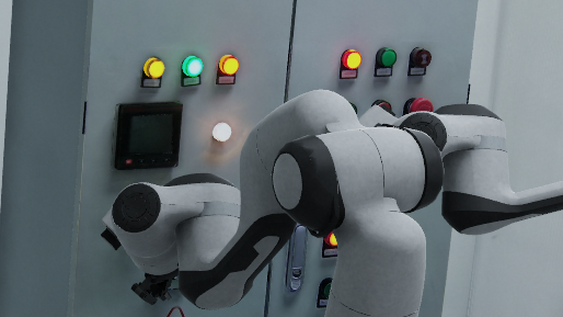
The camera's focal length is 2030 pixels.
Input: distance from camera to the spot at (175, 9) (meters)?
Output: Roughly 2.96 m
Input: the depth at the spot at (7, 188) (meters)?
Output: Roughly 3.22 m
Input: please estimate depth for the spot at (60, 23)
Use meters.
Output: Roughly 3.00 m
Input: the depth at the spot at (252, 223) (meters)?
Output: Roughly 2.62 m
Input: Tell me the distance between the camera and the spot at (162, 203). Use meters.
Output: Roughly 2.74 m
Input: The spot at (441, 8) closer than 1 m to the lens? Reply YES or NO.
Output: NO
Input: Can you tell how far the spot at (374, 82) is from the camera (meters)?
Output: Roughly 3.17 m
